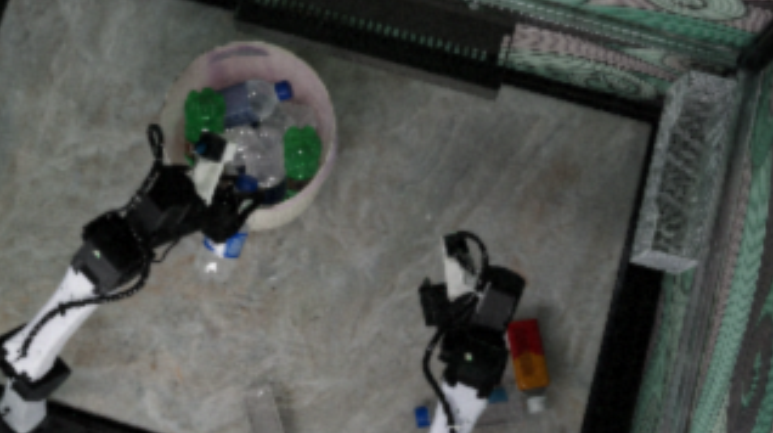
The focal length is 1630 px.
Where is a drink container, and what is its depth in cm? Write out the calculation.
Location: (526, 375)
Endpoints: (520, 318), (536, 400)
Apparent size = sqrt((536 - 520)^2 + (400 - 318)^2) = 84 px
Real size ≈ 12.6 cm
Distance = focal length * real size / apparent size = 1630 * 12.6 / 84 = 244.5 cm
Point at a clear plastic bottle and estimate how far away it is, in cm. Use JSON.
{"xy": [263, 402], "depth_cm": 253.5}
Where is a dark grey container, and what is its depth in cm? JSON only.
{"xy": [484, 83], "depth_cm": 235.4}
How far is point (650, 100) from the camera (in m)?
2.679
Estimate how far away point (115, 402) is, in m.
2.603
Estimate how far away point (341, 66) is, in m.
2.736
